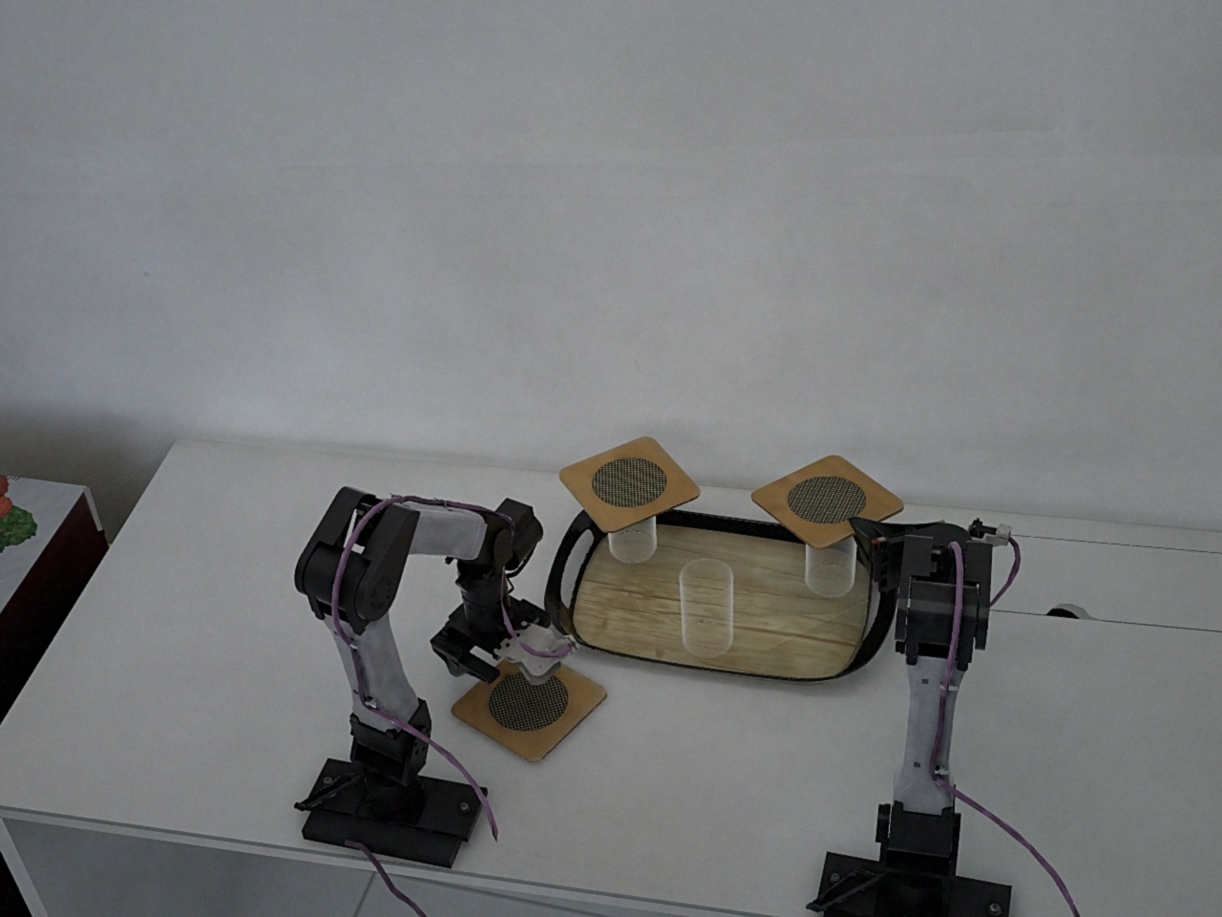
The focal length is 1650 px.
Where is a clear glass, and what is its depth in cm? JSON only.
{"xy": [713, 596], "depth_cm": 206.9}
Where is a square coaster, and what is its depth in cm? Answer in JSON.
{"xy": [810, 501], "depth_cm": 214.8}
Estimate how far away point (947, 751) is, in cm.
171.4
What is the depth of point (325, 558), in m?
1.729
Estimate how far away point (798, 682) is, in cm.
210.0
